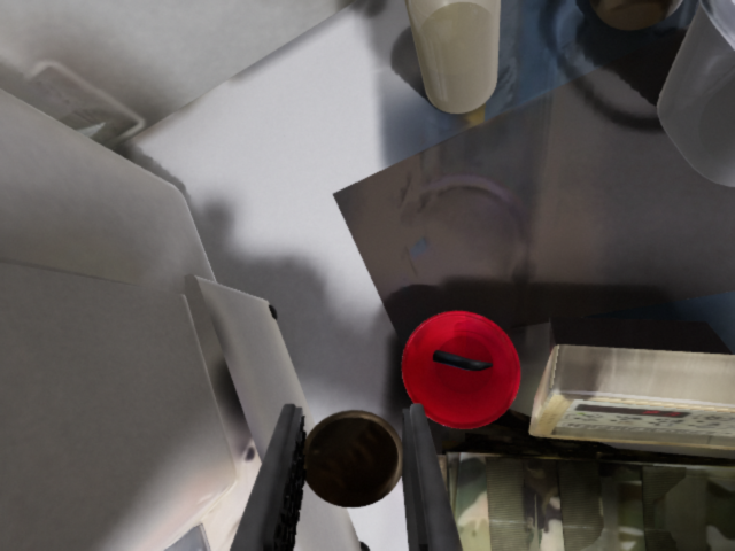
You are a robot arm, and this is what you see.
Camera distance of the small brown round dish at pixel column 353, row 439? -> 15.0 centimeters
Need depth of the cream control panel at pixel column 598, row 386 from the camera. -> 21.9 centimeters
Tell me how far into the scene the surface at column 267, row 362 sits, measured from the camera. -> 36.0 centimeters
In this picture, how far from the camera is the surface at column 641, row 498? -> 30.2 centimeters
